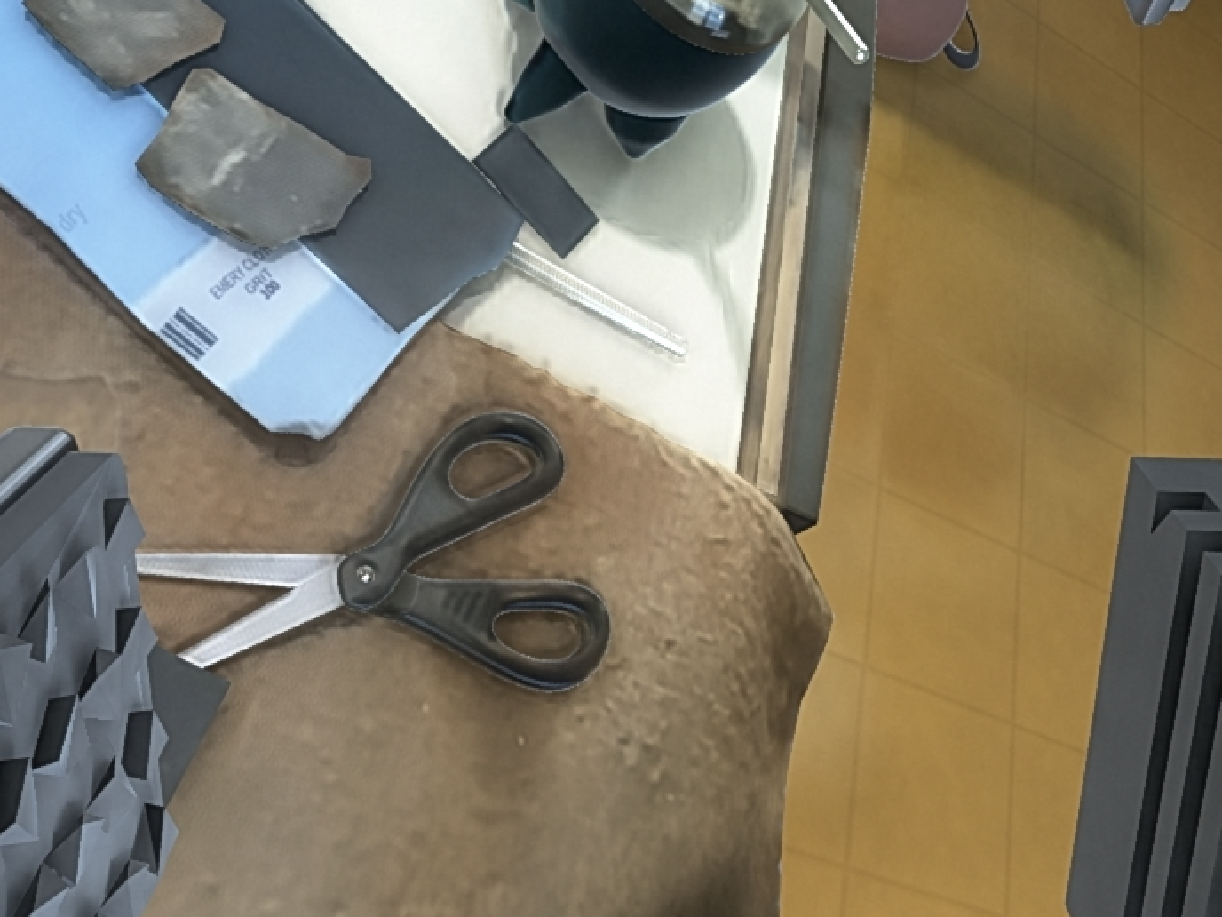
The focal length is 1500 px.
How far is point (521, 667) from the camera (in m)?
0.486
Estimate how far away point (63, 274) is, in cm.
45.7
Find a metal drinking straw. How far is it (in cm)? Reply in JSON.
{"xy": [855, 47], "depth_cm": 46.0}
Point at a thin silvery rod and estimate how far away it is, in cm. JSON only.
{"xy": [666, 340], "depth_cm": 57.4}
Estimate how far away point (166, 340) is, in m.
0.459
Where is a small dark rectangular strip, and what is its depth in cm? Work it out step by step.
Position in the image: (563, 207)
Edges: (492, 140), (580, 239)
Apparent size = √((580 - 492)² + (239 - 140)²) = 132 px
Real size ≈ 5.0 cm
Distance from the camera = focal length · real size / apparent size = 1500 · 5.0 / 132 = 56.8 cm
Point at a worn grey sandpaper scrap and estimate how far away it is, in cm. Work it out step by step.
Position in the image: (286, 189)
Edges: (165, 120), (340, 220)
Apparent size = √((340 - 165)² + (220 - 120)²) = 202 px
Real size ≈ 6.3 cm
Distance from the camera = focal length · real size / apparent size = 1500 · 6.3 / 202 = 46.8 cm
